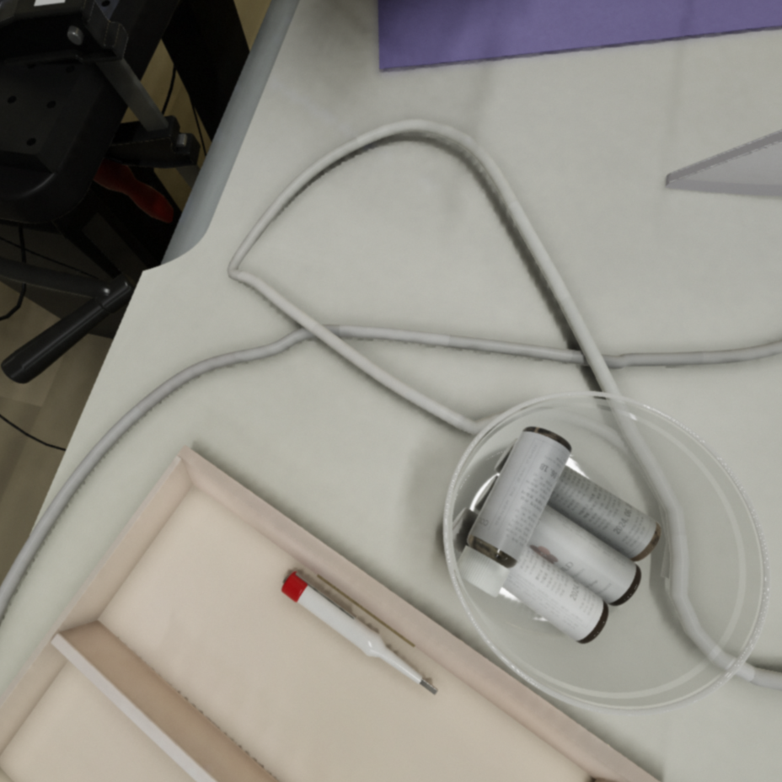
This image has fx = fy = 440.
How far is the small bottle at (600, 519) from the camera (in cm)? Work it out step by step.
True span ≈ 2.2 cm
Endpoints: (591, 534), (616, 496)
Apparent span = √((616 - 591)² + (534 - 496)²) = 45 px
Depth = focal length × true span / apparent span = 440 × 2.2 / 45 = 21.5 cm
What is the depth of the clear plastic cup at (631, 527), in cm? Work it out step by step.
True span ≈ 11.5 cm
Endpoints: (501, 659), (712, 447)
Apparent span = √((712 - 501)² + (659 - 447)²) = 299 px
Depth = focal length × true span / apparent span = 440 × 11.5 / 299 = 16.9 cm
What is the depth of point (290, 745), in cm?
22.1
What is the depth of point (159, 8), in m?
0.336
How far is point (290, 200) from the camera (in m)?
0.309
